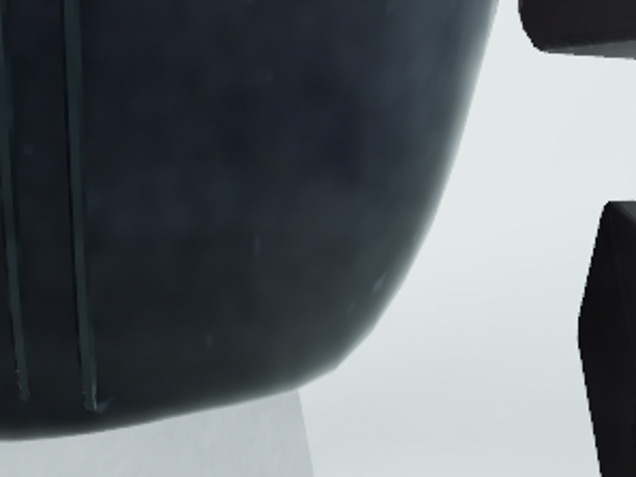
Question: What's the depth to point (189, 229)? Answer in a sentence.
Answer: It's about 11.9 centimetres away.

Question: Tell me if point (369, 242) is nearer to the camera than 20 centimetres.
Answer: yes

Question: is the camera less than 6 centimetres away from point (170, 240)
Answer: no

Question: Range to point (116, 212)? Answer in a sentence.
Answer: That's 11.8 centimetres.

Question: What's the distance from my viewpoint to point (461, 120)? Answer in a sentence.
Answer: It's about 12.8 centimetres away.

